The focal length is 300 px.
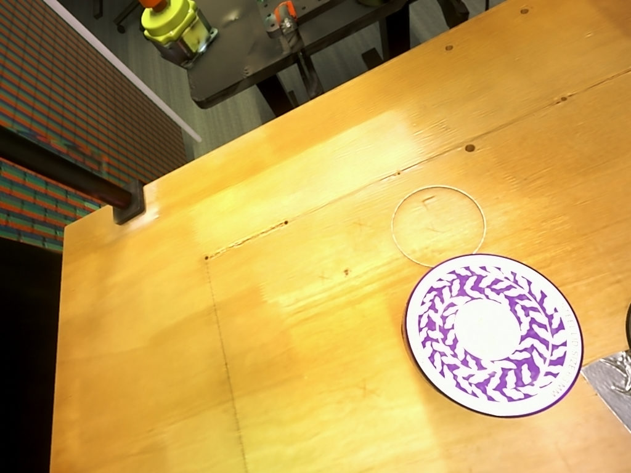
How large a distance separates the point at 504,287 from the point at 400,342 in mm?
142

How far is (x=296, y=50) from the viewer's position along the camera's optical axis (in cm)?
40.3

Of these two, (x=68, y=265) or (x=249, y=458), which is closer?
(x=249, y=458)

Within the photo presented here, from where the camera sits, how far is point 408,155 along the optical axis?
0.306 meters

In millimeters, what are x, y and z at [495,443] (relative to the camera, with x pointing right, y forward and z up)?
(128, 213, -146)

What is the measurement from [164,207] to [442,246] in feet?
1.098

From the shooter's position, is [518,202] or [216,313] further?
[216,313]

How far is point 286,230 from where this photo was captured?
0.321m

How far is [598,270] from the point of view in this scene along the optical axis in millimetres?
227

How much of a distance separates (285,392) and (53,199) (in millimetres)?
785

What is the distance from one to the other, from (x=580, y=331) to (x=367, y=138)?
0.261 meters

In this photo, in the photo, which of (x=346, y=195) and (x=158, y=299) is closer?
(x=346, y=195)

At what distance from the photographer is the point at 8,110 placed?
70.6cm

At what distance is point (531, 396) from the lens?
0.112 meters

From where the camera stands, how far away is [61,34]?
990mm

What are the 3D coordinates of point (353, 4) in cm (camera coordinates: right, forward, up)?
(5.4, 42.4, 32.9)

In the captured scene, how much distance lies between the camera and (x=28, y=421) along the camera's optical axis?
0.401 m

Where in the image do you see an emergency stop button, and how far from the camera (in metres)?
(182, 37), 0.462 metres
